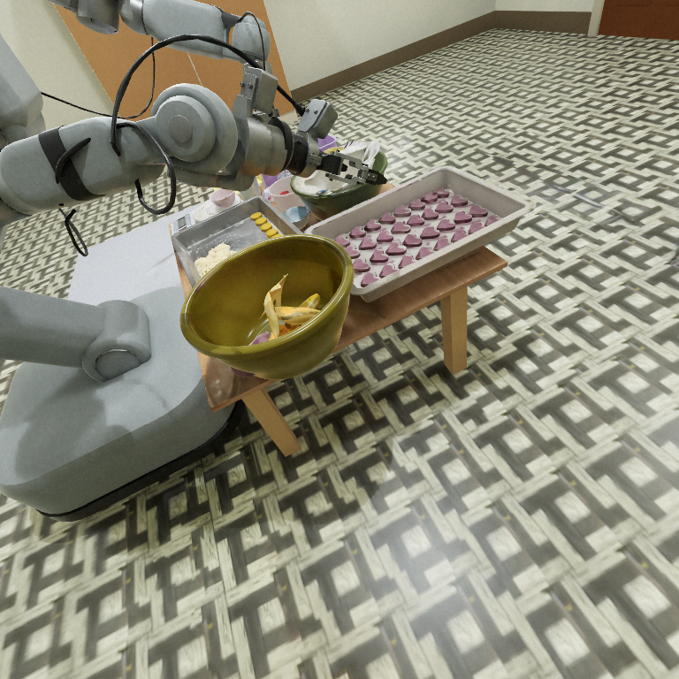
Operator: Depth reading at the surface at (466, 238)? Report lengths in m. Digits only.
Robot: 0.742
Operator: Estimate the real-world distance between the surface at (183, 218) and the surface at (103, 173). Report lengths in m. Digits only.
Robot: 0.926
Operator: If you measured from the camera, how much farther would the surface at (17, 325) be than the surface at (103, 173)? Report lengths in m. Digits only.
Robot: 0.400
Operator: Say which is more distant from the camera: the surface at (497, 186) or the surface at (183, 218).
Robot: surface at (183, 218)
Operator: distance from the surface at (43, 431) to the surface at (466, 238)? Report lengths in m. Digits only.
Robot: 1.053
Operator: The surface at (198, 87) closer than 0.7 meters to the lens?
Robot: yes
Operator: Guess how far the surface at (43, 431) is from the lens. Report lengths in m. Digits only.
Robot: 0.903
